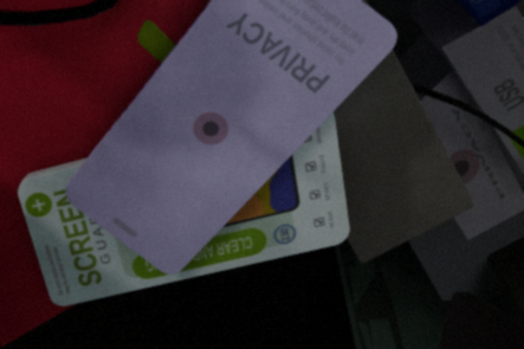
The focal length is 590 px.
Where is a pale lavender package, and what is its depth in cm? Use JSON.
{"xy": [195, 131], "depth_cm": 24.2}
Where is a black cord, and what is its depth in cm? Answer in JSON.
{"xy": [37, 20], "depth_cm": 17.5}
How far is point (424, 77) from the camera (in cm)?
67.5
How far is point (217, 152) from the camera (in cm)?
24.6
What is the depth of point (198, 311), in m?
1.784
